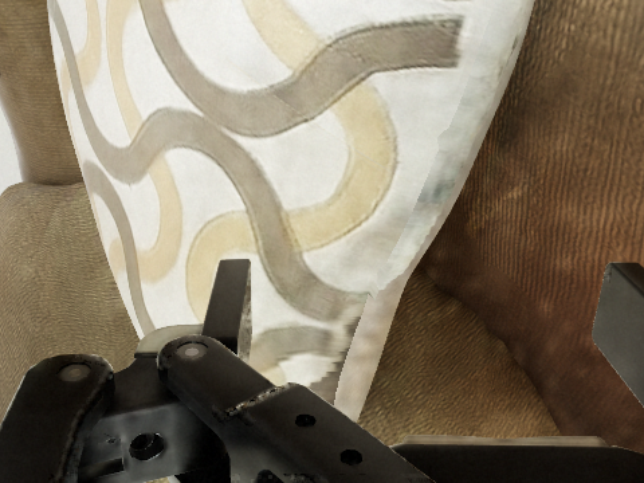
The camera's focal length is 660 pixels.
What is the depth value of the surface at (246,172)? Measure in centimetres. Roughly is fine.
31 centimetres or so.
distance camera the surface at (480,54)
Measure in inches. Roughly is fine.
10 inches, roughly.
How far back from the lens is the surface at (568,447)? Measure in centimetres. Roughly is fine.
About 10 centimetres from the camera.
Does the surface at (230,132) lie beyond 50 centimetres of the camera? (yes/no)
no
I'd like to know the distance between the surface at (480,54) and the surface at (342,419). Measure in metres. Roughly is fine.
They're about 0.21 metres apart.
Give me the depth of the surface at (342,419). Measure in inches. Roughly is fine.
It's 4 inches away.
